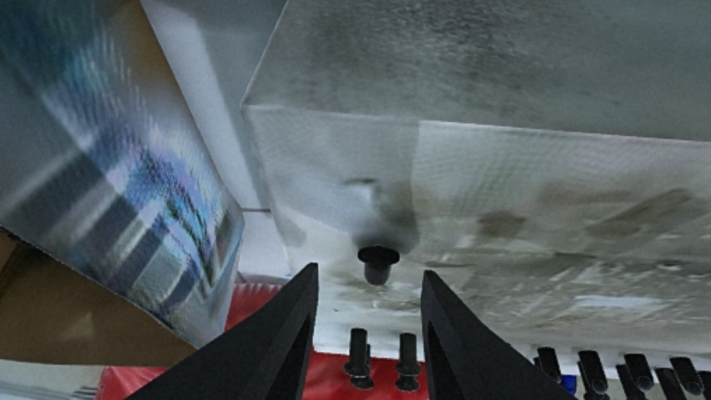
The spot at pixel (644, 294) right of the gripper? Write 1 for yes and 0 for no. 1
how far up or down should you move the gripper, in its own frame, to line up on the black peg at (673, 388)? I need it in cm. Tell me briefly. Shift 12.2 cm down.
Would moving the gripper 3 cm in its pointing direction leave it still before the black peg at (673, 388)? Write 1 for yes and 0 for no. 1
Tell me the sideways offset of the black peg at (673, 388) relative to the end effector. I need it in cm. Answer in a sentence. Taken left-right from the claw, the black peg at (673, 388) is located 18.1 cm right.
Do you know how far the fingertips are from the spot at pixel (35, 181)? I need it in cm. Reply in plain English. Straight-line range from the fingertips to the spot at pixel (35, 181): 11.8 cm.
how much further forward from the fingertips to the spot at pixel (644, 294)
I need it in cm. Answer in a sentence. Along where the gripper points, the separation between its tips and the spot at pixel (644, 294) is 2.0 cm.
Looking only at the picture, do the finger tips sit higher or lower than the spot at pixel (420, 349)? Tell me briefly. The finger tips are higher in the picture.
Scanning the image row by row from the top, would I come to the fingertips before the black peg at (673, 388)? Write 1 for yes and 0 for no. 1.
